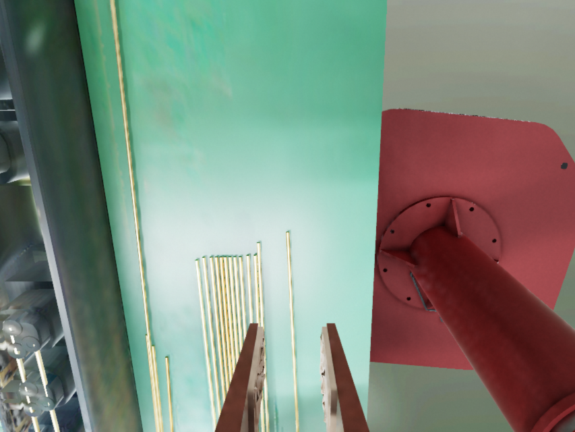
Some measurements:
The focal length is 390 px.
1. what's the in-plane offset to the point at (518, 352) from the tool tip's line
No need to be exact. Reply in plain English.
Needs 10 inches to the right and 6 inches down to point at the point at (518, 352).
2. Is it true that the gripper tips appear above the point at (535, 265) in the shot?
No.
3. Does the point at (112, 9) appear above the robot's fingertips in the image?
Yes.
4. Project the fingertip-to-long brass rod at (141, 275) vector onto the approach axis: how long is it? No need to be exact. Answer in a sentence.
It's 4 inches.
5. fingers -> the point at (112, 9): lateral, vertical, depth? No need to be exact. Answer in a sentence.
The move is 4 inches to the left, 6 inches up and 4 inches forward.
